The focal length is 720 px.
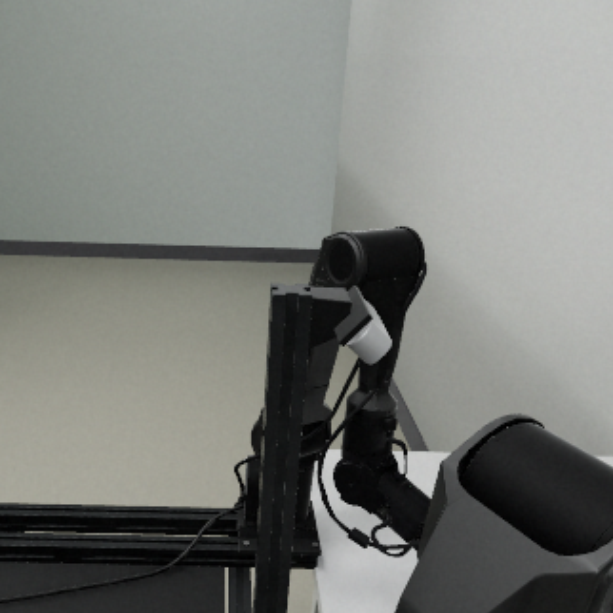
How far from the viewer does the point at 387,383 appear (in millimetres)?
811

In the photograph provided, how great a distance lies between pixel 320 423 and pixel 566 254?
3.193 ft

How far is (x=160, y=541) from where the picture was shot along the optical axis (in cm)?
95.2

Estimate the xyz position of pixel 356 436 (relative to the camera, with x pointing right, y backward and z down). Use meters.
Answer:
(0.055, -0.811, 0.149)

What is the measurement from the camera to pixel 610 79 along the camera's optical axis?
62.75 inches

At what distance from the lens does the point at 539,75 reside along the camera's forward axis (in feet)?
6.365

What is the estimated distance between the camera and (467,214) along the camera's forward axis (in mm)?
2407

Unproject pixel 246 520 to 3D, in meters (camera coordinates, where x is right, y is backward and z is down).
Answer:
(-0.082, -0.956, 0.294)

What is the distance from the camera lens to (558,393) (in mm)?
1685

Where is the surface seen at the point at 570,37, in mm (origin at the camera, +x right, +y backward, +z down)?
(576, -1791, -583)

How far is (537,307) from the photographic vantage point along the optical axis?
1.834m

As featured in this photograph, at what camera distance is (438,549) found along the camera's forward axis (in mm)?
319

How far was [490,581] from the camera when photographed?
29.7cm
